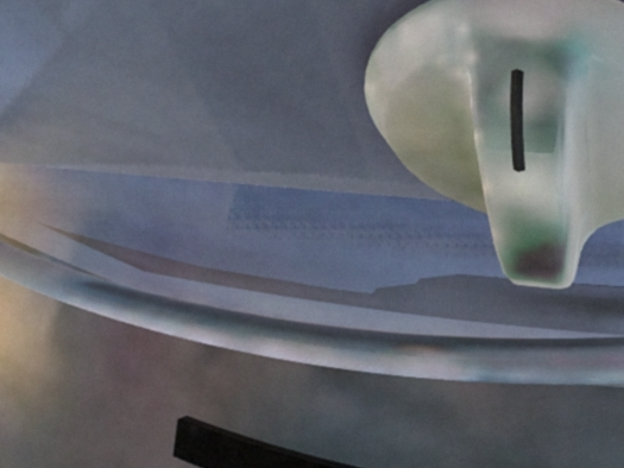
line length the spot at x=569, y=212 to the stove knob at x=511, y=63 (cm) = 2.3
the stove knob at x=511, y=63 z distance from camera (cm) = 6.1
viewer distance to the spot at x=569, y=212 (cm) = 7.2
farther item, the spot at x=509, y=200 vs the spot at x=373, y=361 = spot at x=373, y=361
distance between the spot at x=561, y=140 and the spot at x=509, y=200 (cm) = 1.0
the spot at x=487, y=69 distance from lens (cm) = 6.3
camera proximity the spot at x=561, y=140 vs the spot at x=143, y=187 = spot at x=561, y=140
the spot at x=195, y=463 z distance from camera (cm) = 87.5
